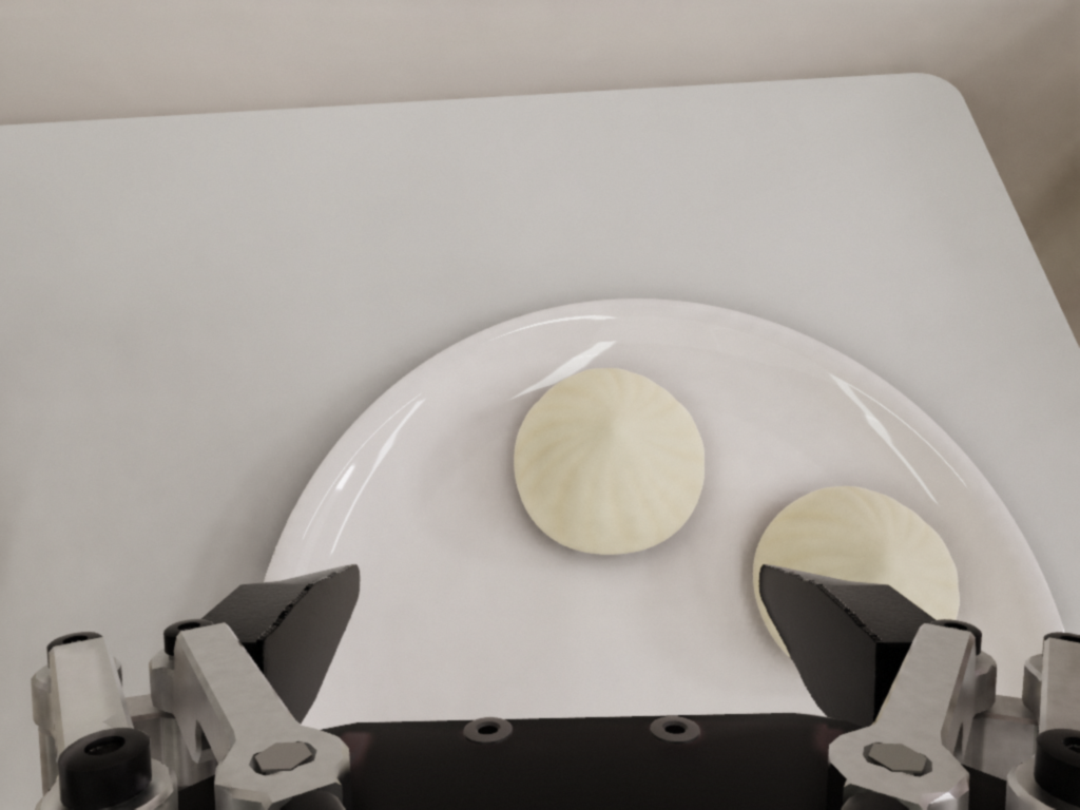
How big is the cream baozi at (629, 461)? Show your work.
Real size ≈ 8.0 cm
Edge pixels: (513, 461), (704, 461)
Apparent size = 704 − 513 = 191 px
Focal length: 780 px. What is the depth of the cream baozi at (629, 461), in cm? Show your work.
Distance = focal length × real size / apparent size = 780 × 8.0 / 191 = 32.7 cm
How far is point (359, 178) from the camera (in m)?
0.438
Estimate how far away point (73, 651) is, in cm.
8.8
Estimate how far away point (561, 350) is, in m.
0.370
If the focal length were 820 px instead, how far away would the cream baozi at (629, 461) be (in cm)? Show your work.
Distance = focal length × real size / apparent size = 820 × 8.0 / 191 = 34.3 cm
